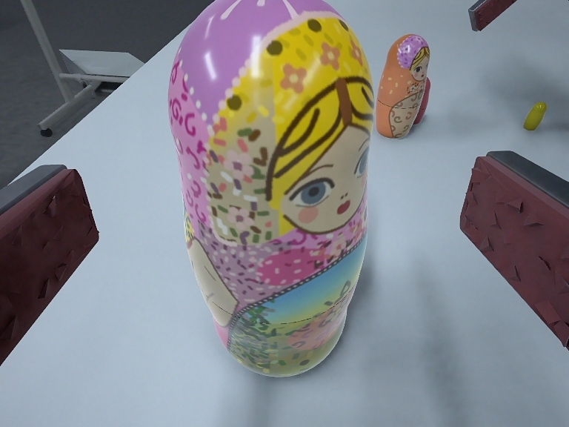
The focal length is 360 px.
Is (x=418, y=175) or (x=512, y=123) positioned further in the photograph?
(x=512, y=123)

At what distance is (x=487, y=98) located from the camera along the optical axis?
0.41 metres

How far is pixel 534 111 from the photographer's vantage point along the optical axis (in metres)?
0.35

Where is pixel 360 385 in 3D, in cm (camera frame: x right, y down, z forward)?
(4.0, 9.0, 18.7)

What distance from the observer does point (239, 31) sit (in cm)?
8.6

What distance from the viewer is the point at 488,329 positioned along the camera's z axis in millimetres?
209

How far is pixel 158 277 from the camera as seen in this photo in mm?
238

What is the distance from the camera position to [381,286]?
0.23 meters

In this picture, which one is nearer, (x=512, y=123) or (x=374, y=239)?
(x=374, y=239)

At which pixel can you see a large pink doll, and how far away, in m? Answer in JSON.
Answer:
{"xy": [257, 174], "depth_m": 0.095}

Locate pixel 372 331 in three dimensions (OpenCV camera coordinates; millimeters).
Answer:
(51, 69, 209)

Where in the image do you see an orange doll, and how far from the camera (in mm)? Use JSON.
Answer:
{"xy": [410, 83], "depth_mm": 311}

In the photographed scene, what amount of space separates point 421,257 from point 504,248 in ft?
0.64

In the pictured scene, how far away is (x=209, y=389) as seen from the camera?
18.7cm

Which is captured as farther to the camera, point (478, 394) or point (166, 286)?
point (166, 286)

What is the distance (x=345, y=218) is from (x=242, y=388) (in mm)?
121

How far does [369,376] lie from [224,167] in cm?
15.0

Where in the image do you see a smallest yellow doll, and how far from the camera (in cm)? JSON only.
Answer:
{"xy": [532, 118], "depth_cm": 35.3}

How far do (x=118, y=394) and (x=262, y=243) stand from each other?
0.451 feet

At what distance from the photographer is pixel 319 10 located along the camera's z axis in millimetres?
91
